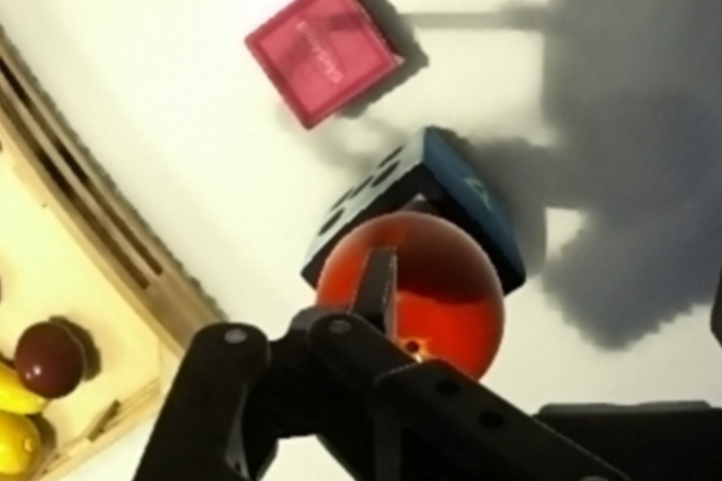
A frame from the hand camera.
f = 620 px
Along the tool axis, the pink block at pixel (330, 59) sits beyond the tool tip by 130 millimeters.
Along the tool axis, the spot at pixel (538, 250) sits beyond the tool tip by 180 millimeters.
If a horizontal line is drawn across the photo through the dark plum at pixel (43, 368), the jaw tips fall above it.
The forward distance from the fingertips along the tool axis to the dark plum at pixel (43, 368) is 125 millimeters.
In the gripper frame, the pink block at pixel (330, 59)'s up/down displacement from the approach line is 41 millimeters up.
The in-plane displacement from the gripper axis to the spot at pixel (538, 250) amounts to 23 millimeters right and 77 millimeters down.
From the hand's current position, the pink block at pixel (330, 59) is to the left.
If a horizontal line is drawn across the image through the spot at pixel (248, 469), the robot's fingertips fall above it.
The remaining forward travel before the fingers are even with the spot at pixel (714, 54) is 185 millimeters.
